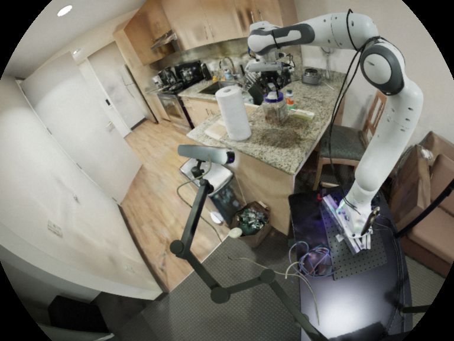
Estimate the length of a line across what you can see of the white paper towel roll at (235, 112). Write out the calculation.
Physical size ≈ 12.5 cm
Opposite edges: (222, 117), (245, 109)
Apparent size = √((245 - 222)² + (117 - 109)²) = 24 px
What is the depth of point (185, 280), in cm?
135.7
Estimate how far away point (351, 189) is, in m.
0.568
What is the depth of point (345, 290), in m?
0.470
